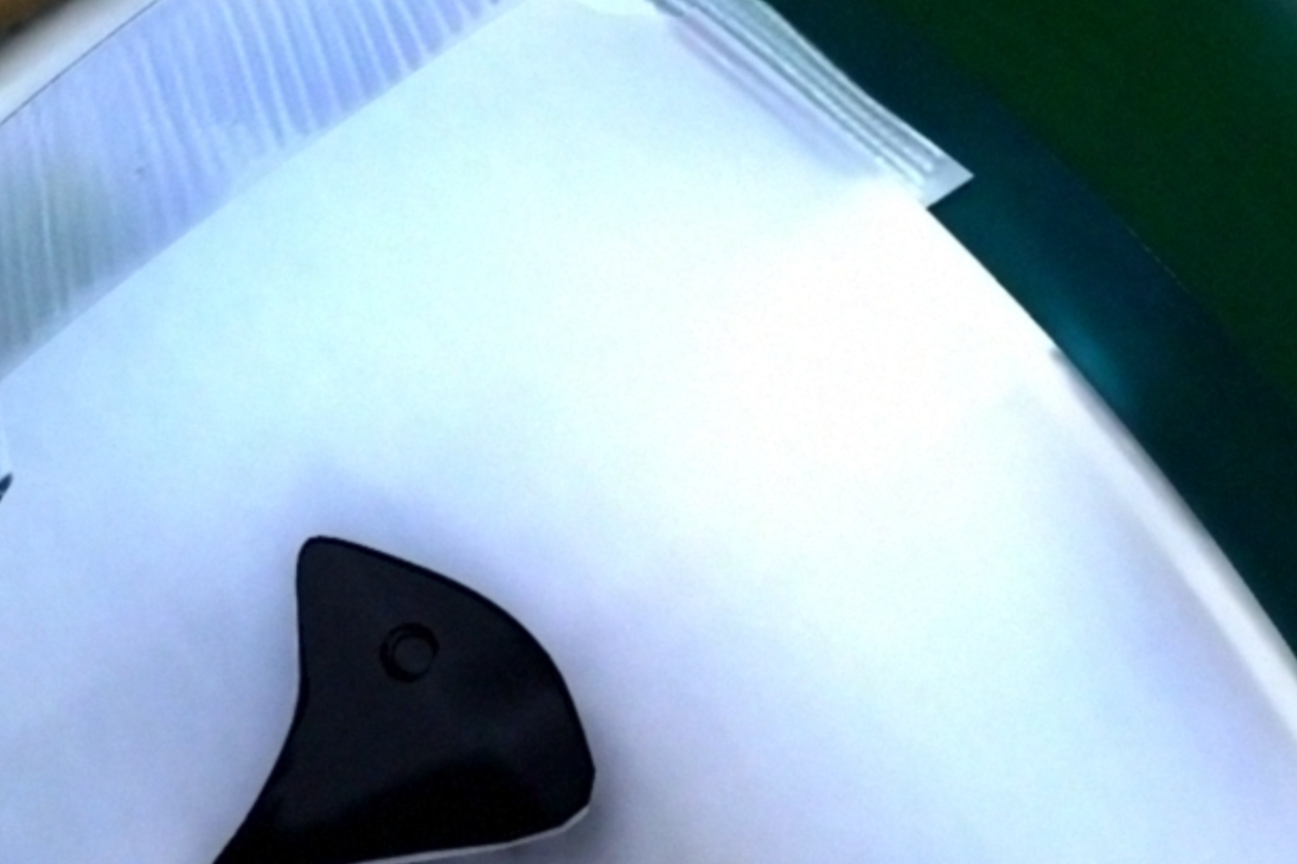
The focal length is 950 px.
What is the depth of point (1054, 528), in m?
0.171
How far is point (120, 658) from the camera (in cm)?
17.9
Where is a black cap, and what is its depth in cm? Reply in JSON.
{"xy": [440, 694], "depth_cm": 14.1}
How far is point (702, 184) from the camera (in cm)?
20.8
